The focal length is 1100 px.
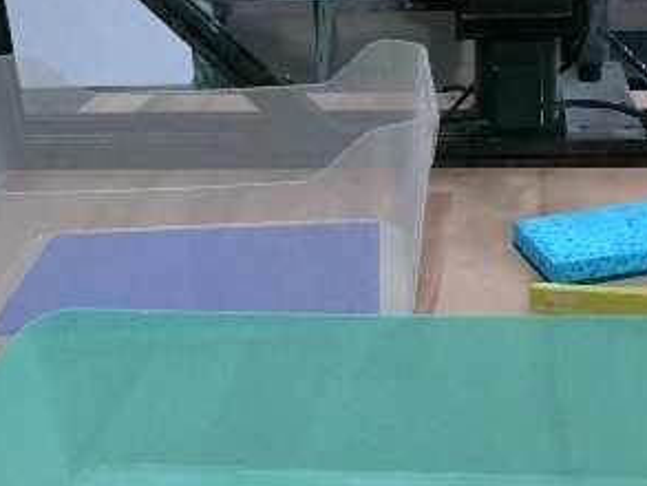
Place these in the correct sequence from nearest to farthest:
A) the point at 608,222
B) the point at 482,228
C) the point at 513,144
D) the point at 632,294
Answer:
the point at 632,294 → the point at 608,222 → the point at 482,228 → the point at 513,144

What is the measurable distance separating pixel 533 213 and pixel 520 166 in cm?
8.0

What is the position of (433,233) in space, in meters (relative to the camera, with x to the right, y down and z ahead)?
(0.064, -0.006, 0.640)

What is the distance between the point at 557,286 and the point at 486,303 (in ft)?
0.13

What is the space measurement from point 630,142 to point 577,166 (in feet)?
0.12

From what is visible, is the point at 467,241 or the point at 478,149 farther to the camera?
the point at 478,149

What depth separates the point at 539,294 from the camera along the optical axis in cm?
53.5

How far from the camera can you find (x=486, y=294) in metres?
0.56

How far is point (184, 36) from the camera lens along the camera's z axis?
0.73 metres

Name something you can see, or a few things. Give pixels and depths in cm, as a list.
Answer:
- blue sponge (601, 250): 56.5 cm

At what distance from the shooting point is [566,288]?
524mm

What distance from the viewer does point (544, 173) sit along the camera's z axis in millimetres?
721

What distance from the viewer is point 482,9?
27.21 inches

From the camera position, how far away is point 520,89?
708 millimetres

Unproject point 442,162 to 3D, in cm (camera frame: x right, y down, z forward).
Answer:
(8.0, -5.4, 73.8)

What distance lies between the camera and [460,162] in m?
0.74

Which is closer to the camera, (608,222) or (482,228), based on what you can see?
(608,222)

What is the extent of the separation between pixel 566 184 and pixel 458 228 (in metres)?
0.10
